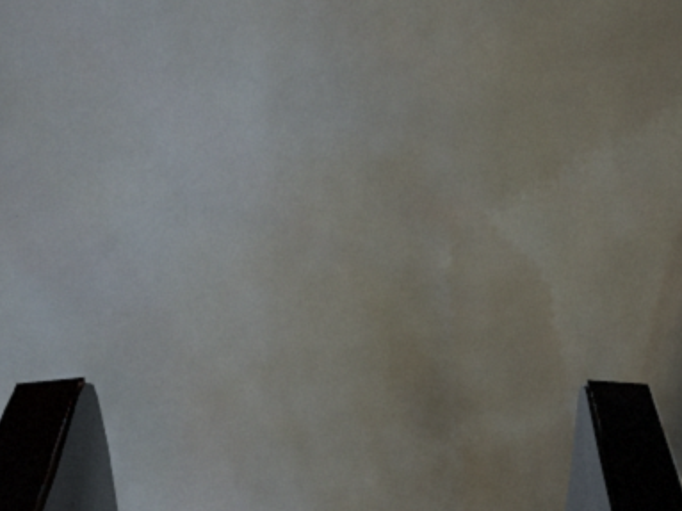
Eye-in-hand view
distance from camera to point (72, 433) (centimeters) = 9.7
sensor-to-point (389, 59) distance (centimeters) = 15.4
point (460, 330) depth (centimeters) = 18.1
